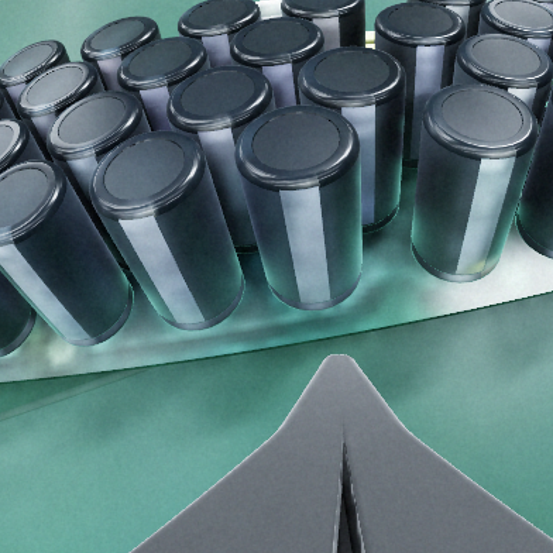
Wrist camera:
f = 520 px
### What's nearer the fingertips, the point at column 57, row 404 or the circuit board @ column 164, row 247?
The circuit board @ column 164, row 247.

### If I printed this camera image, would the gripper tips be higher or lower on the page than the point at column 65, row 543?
Higher.

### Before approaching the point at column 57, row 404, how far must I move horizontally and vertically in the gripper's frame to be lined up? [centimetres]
10.2 cm left, then 6.0 cm down.

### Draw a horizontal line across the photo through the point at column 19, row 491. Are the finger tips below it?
No.

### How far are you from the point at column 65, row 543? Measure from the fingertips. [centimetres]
12.0 cm.

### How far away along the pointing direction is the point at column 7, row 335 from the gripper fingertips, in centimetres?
6.4 cm.

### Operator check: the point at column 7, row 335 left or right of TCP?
Left.

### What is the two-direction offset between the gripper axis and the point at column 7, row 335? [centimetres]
12.4 cm left, then 3.9 cm down.

